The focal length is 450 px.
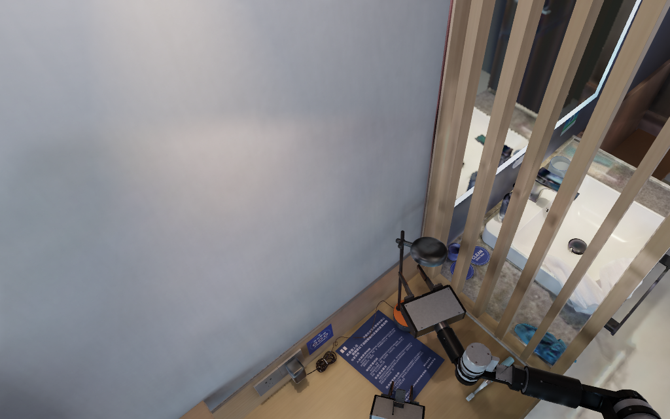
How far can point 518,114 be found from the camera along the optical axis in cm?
137.4

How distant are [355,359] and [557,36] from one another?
1122 mm

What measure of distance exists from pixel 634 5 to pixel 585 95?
322 millimetres

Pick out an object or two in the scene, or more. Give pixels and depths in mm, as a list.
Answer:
- desk lamp (433, 249): 1175 mm
- charger plug (294, 369): 1295 mm

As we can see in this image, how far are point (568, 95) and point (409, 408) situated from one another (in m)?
1.165

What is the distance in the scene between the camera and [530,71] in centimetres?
124.9

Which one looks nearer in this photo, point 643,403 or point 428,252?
point 643,403

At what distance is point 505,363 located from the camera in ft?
4.540

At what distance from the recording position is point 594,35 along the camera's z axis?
4.547 ft

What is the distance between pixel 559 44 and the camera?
49.92 inches

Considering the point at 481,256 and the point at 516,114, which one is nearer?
the point at 516,114

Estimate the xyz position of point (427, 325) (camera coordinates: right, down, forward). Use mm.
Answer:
(229, 286, 1108)

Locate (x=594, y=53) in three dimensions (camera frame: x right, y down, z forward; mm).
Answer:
(855, -514, 1476)

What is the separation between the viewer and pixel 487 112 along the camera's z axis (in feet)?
4.035

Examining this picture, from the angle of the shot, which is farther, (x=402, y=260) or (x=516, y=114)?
(x=516, y=114)

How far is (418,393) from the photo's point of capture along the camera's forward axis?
4.483ft

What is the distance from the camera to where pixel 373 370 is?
142.0 centimetres

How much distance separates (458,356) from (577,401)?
25.3 centimetres
